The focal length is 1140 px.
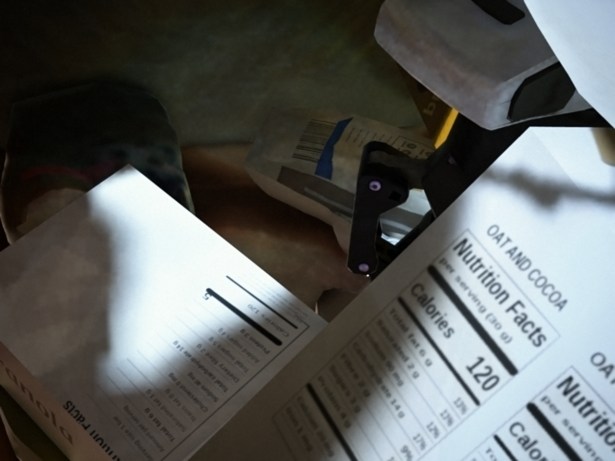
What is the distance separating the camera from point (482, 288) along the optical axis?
13.68 inches

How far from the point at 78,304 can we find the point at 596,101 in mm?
372

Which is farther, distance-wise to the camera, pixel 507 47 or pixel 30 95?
pixel 30 95

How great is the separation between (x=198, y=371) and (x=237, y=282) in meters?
0.051

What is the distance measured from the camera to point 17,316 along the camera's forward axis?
19.15 inches

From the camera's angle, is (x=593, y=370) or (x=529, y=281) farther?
(x=529, y=281)

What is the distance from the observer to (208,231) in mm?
519

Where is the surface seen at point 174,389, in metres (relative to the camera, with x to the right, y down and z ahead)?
(-0.053, 0.063, 0.455)

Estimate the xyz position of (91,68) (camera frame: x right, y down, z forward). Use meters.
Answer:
(-0.128, -0.096, 0.675)

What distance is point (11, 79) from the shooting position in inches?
26.40

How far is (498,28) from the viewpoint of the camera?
40.0cm

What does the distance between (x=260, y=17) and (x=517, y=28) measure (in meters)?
0.308

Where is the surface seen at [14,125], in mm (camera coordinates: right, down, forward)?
(-165, -59, 640)

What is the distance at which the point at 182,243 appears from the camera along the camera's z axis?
0.514 meters

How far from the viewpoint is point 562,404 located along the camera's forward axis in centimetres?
31.5

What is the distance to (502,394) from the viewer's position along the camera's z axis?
12.89 inches

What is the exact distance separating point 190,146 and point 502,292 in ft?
1.356

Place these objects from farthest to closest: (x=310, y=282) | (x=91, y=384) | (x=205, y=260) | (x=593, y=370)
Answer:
(x=310, y=282) > (x=205, y=260) > (x=91, y=384) > (x=593, y=370)

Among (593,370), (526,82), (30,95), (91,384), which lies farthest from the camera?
(30,95)

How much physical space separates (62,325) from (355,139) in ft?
0.770

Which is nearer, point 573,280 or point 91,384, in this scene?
point 573,280

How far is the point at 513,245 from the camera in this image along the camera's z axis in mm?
347
